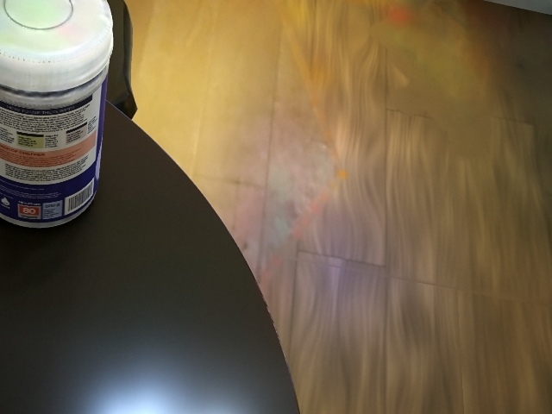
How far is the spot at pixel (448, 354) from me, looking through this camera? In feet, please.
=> The spot at pixel (448, 354) has a depth from the camera of 5.5ft.
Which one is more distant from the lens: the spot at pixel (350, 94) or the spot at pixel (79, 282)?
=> Of the two, the spot at pixel (350, 94) and the spot at pixel (79, 282), the farther is the spot at pixel (350, 94).
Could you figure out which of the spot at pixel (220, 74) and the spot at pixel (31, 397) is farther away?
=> Looking at the spot at pixel (220, 74) and the spot at pixel (31, 397), the one further back is the spot at pixel (220, 74).
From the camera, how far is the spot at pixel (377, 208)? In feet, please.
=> The estimated depth of the spot at pixel (377, 208) from the camera is 6.1ft.
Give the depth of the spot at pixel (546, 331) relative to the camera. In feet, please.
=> Looking through the camera, the spot at pixel (546, 331) is about 5.8ft away.
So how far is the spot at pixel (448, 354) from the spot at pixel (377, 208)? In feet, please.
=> Measured point to point, the spot at pixel (448, 354) and the spot at pixel (377, 208) are 1.1ft apart.
